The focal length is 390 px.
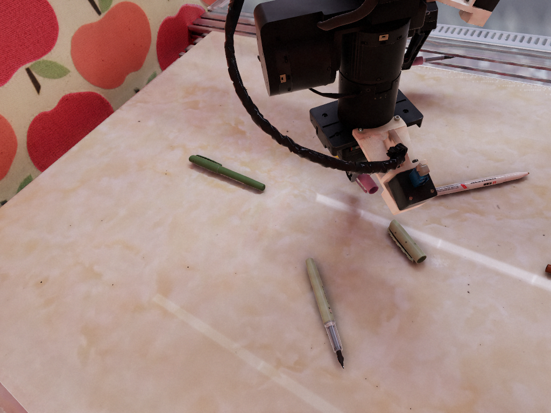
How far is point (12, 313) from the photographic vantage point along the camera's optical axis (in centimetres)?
49.2

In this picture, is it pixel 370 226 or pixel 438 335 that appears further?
pixel 370 226

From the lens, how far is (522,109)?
552 mm

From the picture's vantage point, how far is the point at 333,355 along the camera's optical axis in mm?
390

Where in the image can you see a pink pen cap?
[362,178]

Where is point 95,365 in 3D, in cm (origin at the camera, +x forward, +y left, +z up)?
(42.9, 19.6, -17.4)

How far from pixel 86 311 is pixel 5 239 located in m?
0.21

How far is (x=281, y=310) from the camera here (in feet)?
1.41

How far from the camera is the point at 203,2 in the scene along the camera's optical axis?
0.92 m

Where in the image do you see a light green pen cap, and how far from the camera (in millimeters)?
[410,242], 437 millimeters

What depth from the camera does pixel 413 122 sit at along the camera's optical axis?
396 millimetres

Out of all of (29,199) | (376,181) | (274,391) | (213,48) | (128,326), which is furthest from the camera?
(213,48)

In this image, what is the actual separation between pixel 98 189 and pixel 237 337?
0.34 meters

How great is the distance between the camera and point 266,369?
1.291 feet

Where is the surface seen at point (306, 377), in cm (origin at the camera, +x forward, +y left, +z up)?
(38.2, -3.0, -16.6)

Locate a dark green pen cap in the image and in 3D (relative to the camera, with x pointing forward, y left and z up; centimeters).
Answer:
[210, 165], at (57.6, 9.5, 6.0)

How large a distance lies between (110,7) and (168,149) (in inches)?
12.68

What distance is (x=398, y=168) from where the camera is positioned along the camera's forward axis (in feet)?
1.16

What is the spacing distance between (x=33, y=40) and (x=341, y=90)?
1.828ft

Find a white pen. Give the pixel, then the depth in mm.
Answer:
(451, 190), 478 mm

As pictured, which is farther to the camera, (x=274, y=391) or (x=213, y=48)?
(x=213, y=48)
